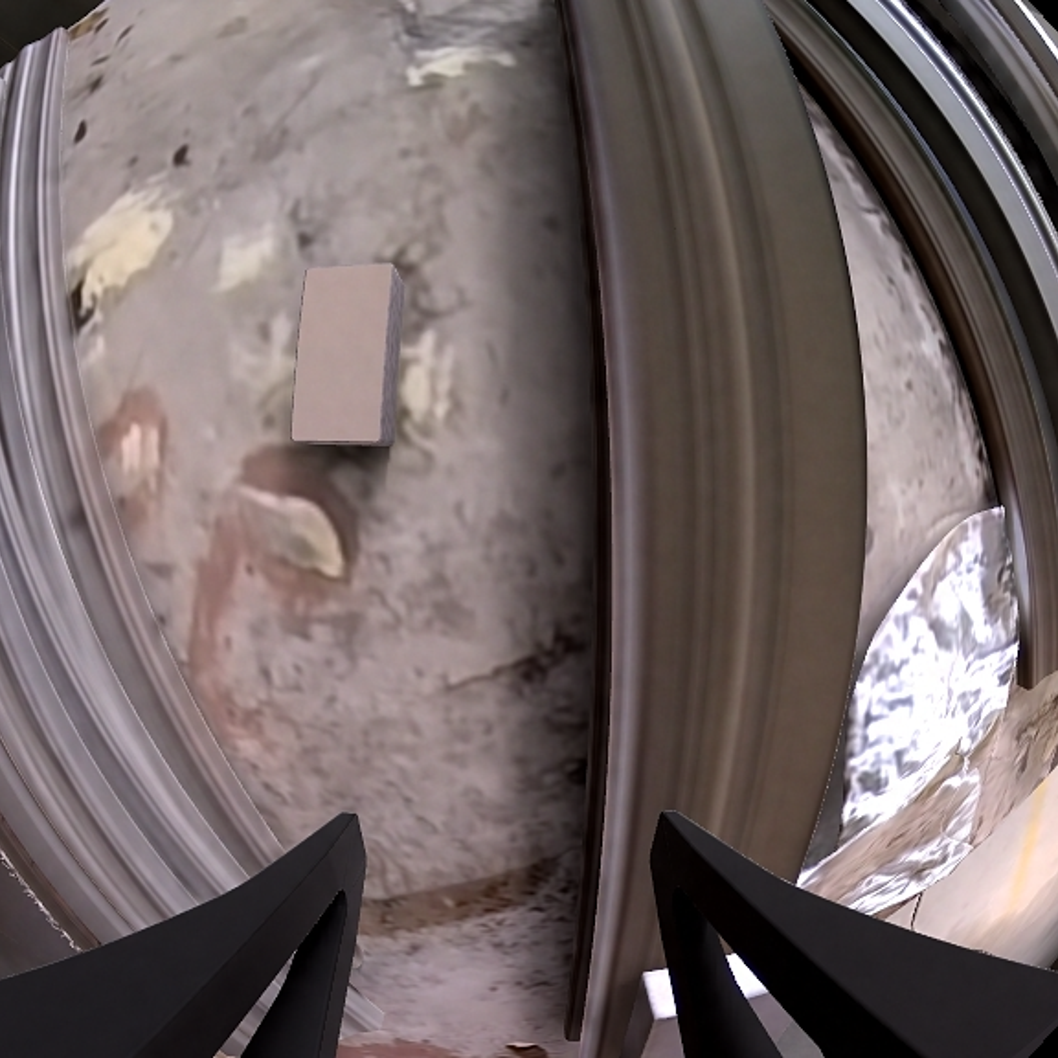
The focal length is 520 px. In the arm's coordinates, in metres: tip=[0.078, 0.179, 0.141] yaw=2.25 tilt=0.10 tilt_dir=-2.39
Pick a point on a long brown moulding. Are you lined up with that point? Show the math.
Long brown moulding: at (1046, 551)
Going straight down, the gripper lands at: (505, 656)
Offset right in the picture ≈ 0.280 m
Offset up in the picture ≈ 0.038 m
Picture right, in the arm's axes = (cos(yaw), sin(yaw)) = (cos(2.25), sin(2.25)) = (-0.628, 0.778)
Picture up, in the arm's axes = (-sin(yaw), cos(yaw)) = (-0.778, -0.628)
Move = offset right × picture right + offset up × picture up = 0.280 × (-0.628, 0.778) + 0.038 × (-0.778, -0.628) = (-0.205, 0.194) m
New position = tip + move = (0.078, 0.179) + (-0.205, 0.194) = (-0.127, 0.373) m
Distance to move = √((-0.205)² + 0.194²) = 0.282 m
Lined up (within 0.02 m)? 0.282 ≥ 0.02, so no
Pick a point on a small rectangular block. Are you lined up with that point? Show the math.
Small rectangular block: at (364, 375)
Going straight down, the gripper lands at: (505, 656)
Offset right in the picture ≈ -0.044 m
Offset up in the picture ≈ 0.096 m
Picture right, in the arm's axes = (cos(yaw), sin(yaw)) = (cos(2.25), sin(2.25)) = (-0.628, 0.778)
Picture up, in the arm's axes = (-sin(yaw), cos(yaw)) = (-0.778, -0.628)
Move = offset right × picture right + offset up × picture up = -0.044 × (-0.628, 0.778) + 0.096 × (-0.778, -0.628) = (-0.047, -0.095) m
New position = tip + move = (0.078, 0.179) + (-0.047, -0.095) = (0.031, 0.084) m
Distance to move = √((-0.047)² + (-0.095)²) = 0.106 m
Lined up (within 0.02 m)? 0.106 ≥ 0.02, so no
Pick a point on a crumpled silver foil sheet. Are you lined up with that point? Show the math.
Crumpled silver foil sheet: at (910, 845)
Going straight down, the gripper lands at: (505, 656)
Offset right in the picture ≈ 0.232 m
Offset up in the picture ≈ -0.132 m
Picture right, in the arm's axes = (cos(yaw), sin(yaw)) = (cos(2.25), sin(2.25)) = (-0.628, 0.778)
Picture up, in the arm's axes = (-sin(yaw), cos(yaw)) = (-0.778, -0.628)
Move = offset right × picture right + offset up × picture up = 0.232 × (-0.628, 0.778) + (-0.132) × (-0.778, -0.628) = (-0.043, 0.263) m
New position = tip + move = (0.078, 0.179) + (-0.043, 0.263) = (0.035, 0.442) m
Distance to move = √((-0.043)² + 0.263²) = 0.266 m
Lined up (within 0.02 m)? 0.266 ≥ 0.02, so no
